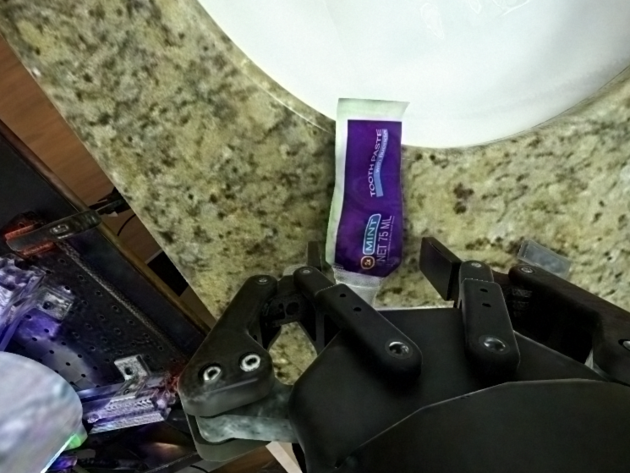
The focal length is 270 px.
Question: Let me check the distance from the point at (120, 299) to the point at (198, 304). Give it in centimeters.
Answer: 96.1

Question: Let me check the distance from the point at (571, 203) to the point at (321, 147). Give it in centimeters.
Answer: 17.4

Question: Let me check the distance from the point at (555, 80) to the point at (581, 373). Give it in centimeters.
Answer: 25.0

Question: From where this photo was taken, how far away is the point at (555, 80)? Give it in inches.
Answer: 8.5

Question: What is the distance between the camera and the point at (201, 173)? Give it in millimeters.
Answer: 176

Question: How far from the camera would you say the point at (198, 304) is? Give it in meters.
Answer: 1.230

